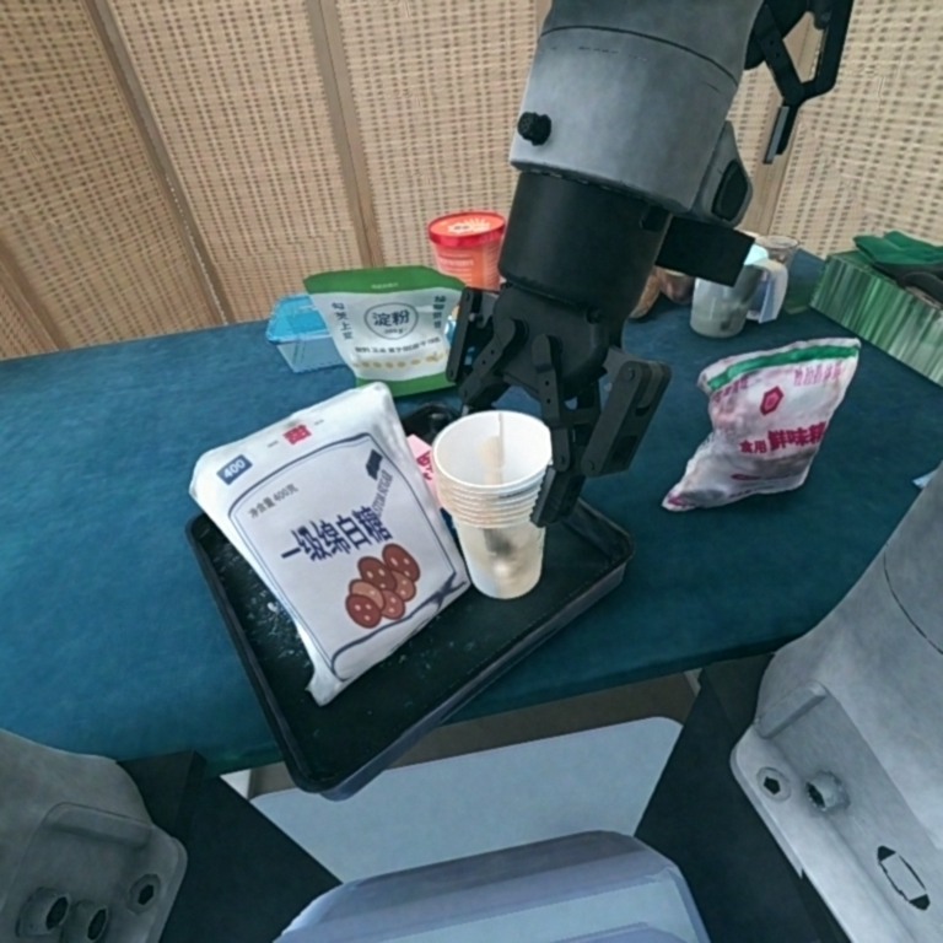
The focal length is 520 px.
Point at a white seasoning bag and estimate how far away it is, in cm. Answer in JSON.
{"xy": [365, 558], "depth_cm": 34.3}
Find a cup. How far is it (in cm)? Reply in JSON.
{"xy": [716, 302], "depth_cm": 64.7}
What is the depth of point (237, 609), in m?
0.414
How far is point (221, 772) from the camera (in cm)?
34.8
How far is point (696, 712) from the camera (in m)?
0.395
